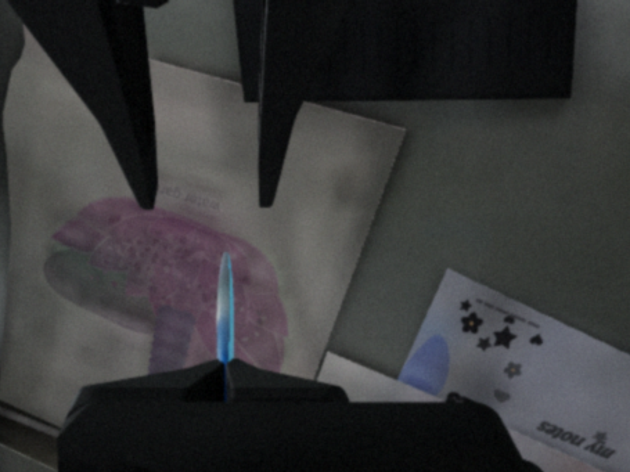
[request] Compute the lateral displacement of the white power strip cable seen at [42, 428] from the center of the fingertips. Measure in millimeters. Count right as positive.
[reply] -149
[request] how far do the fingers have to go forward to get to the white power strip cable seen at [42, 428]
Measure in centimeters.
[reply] 34.7
